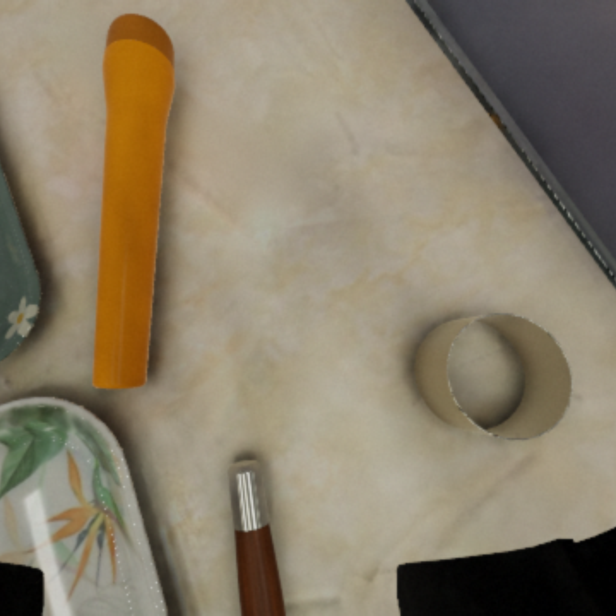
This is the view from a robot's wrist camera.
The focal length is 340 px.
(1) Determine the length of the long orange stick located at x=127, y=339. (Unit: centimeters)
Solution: It's about 22.6 cm long.
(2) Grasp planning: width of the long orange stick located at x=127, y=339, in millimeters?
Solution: My estimate is 34 mm.
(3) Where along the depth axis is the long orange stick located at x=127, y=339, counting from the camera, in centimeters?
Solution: Its depth is about 19.3 cm.
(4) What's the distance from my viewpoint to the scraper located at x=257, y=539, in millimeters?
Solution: It's 185 mm away.
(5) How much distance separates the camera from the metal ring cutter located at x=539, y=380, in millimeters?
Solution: About 204 mm from the camera.
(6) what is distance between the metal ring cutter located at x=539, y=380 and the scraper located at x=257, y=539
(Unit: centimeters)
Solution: They're about 18.8 cm apart.
